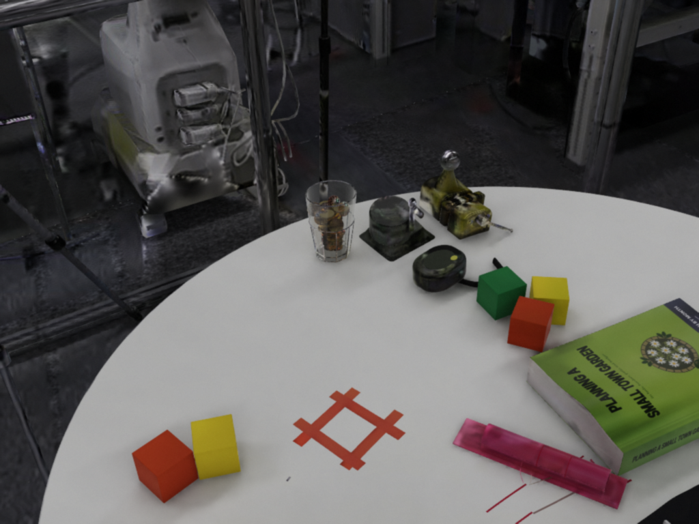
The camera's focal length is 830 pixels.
The depth at the red cube at (162, 470) is 37 inches.
The distance of the green book at (618, 389) from the yellow cube at (220, 429) is about 19 inches.
The yellow cube at (220, 429) appears at a camera distance of 39 inches.
The green book at (618, 389) appears at a camera distance of 40 inches.
